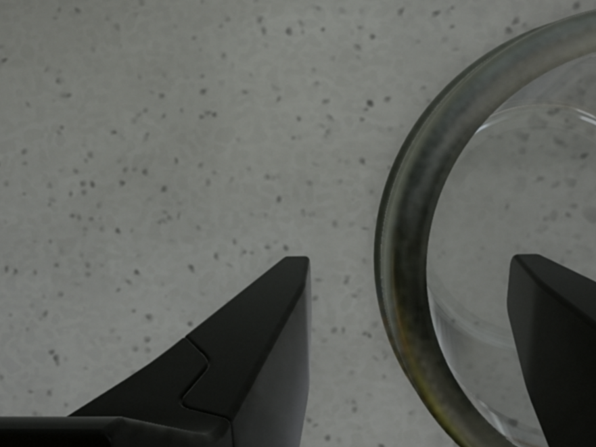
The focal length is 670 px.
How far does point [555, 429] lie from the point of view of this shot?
It's roughly 0.090 meters from the lens.
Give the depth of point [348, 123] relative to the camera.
About 0.182 meters.
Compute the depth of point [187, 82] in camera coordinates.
Point [187, 82] sits about 0.183 meters away.
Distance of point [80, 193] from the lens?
0.188 meters from the camera.
